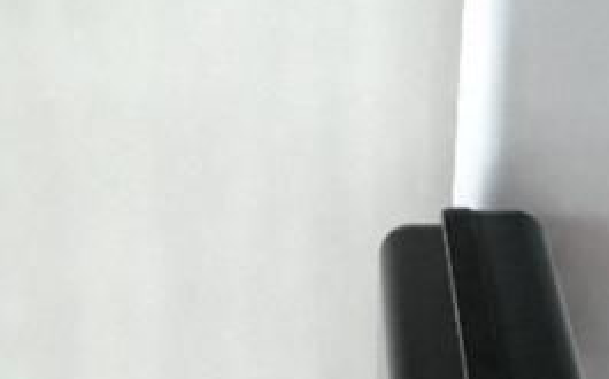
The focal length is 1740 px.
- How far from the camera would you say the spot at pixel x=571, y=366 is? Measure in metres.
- 0.091 m
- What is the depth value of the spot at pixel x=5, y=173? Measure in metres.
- 0.144 m
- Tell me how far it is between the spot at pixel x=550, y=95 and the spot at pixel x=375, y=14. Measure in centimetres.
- 2.7 cm
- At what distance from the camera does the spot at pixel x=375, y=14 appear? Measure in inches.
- 5.2 in
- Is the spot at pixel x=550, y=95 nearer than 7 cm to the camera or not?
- No
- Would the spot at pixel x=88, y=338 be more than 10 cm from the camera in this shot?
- Yes
